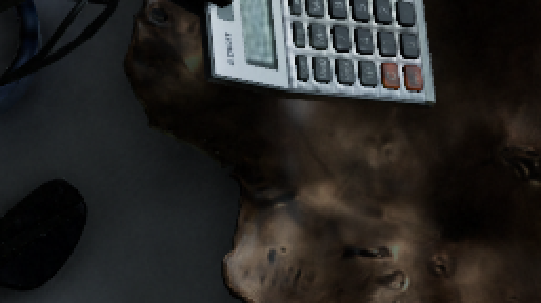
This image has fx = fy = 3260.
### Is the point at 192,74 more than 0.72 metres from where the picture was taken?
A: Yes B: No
A

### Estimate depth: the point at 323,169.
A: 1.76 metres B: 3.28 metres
A

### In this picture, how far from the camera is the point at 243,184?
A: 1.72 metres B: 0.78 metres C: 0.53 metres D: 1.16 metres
A

